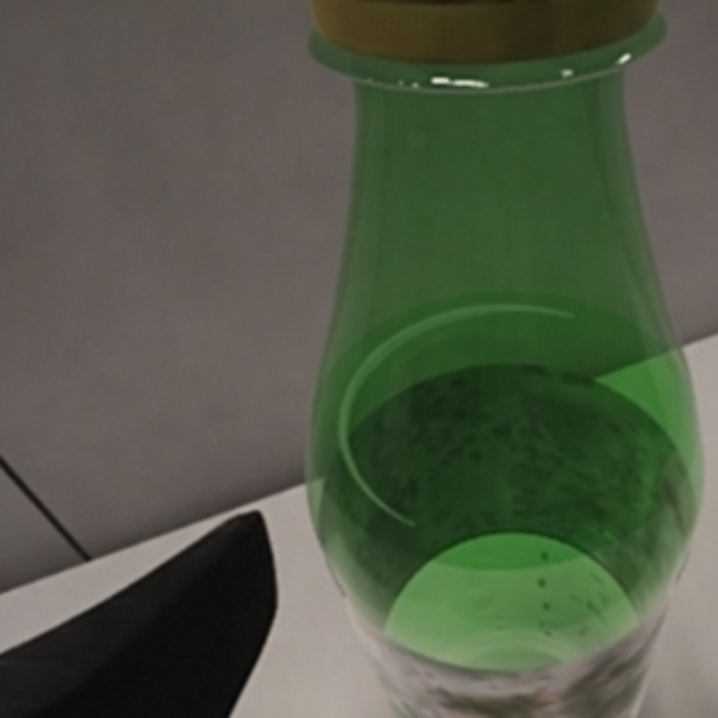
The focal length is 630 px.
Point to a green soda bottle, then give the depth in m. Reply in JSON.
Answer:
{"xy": [434, 394], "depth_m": 0.065}

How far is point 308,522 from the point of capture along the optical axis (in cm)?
30.3

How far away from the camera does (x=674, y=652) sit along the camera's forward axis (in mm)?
217

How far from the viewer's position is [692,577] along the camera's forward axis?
0.780ft

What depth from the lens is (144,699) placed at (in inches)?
3.50

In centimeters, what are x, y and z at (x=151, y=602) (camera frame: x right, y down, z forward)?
(-2.8, 3.6, 9.8)

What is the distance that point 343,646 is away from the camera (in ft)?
0.828

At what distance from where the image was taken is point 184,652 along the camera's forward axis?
99mm

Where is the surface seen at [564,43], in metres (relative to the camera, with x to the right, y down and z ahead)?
(0.015, -0.023, 0.046)

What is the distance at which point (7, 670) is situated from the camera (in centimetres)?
8.3

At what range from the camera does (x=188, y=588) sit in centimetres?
10.2
